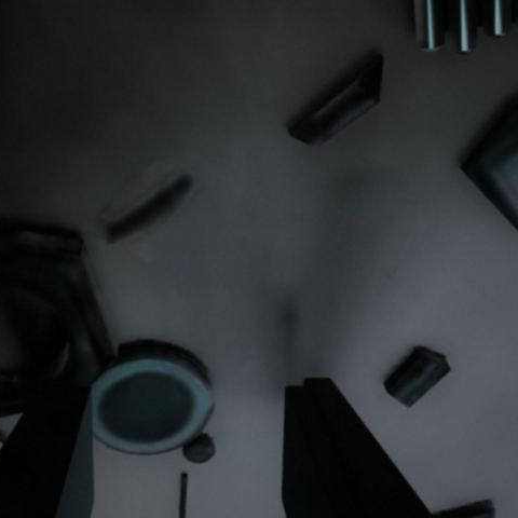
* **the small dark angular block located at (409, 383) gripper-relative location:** Right 3.8 cm, up 0.4 cm and forward 1.5 cm
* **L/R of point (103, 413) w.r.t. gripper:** Left
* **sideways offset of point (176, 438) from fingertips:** Left 0.2 cm
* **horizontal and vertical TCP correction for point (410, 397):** Right 3.9 cm and up 0.1 cm
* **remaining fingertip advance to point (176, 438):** 1.8 cm
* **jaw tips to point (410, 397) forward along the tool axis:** 1.6 cm
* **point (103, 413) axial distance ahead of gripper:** 1.5 cm
